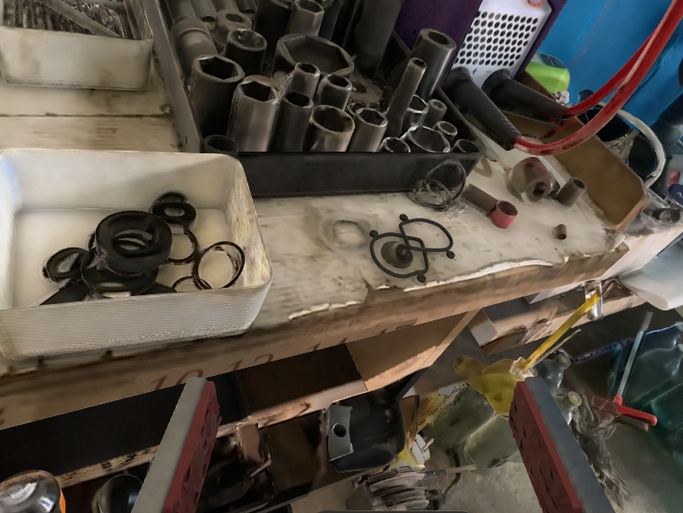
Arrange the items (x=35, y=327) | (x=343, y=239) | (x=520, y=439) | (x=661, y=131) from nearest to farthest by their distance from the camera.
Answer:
(x=520, y=439), (x=35, y=327), (x=343, y=239), (x=661, y=131)

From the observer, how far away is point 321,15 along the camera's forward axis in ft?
1.235

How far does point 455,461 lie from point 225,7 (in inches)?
43.45

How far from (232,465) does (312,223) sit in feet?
1.176

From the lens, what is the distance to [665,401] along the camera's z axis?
140.1 centimetres

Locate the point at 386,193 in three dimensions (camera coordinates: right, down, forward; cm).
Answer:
(3.3, -4.6, 35.7)

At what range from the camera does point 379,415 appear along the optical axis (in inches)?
25.01

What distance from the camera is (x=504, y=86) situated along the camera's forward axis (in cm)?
45.8

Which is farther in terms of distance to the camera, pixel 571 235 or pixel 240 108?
pixel 571 235

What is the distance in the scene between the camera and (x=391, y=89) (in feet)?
1.508

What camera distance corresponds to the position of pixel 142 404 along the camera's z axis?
0.607 m

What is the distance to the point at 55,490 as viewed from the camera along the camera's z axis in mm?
420

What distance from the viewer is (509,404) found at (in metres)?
0.464

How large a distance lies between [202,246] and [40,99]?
0.152 meters

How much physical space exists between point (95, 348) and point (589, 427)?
1.412 meters

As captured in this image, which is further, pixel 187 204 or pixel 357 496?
pixel 357 496

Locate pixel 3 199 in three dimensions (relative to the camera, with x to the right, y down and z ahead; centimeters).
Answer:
(-15.7, -2.6, 22.8)

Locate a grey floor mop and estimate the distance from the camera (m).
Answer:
(589, 422), 1.323 m
